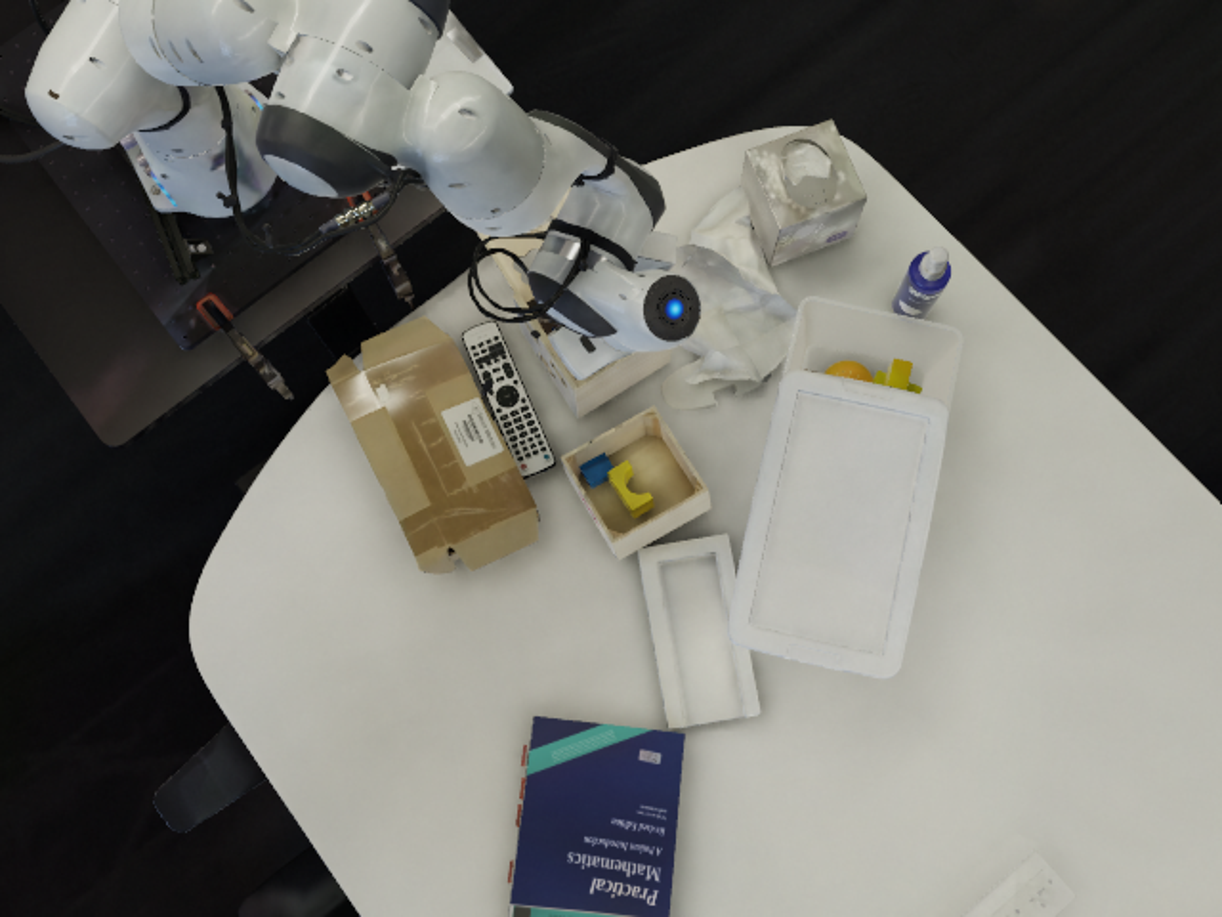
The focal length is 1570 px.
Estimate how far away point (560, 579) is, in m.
1.931
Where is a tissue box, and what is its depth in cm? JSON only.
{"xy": [810, 191], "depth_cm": 195.6}
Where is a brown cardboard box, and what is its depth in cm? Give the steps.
Position in the image: (472, 480)
Edges: (381, 334), (489, 563)
Size in pixels = sqrt((489 - 381)^2 + (563 - 334)^2) = 253 px
Real size: about 31.5 cm
Depth = focal length * real size / size in pixels = 1570 * 31.5 / 253 = 195.5 cm
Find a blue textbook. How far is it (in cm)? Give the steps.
Position in the image: (579, 795)
Edges: (517, 815), (675, 829)
Size in pixels = sqrt((675 - 517)^2 + (829 - 815)^2) = 159 px
Real size: about 18.5 cm
Depth = focal length * real size / size in pixels = 1570 * 18.5 / 159 = 182.7 cm
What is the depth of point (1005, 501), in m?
1.942
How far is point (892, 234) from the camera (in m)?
2.016
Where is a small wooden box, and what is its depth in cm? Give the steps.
Position in the image: (621, 533)
Edges: (607, 431), (667, 532)
Size in pixels = sqrt((667 - 607)^2 + (532 - 431)^2) = 117 px
Real size: about 14.2 cm
Depth = focal length * real size / size in pixels = 1570 * 14.2 / 117 = 190.5 cm
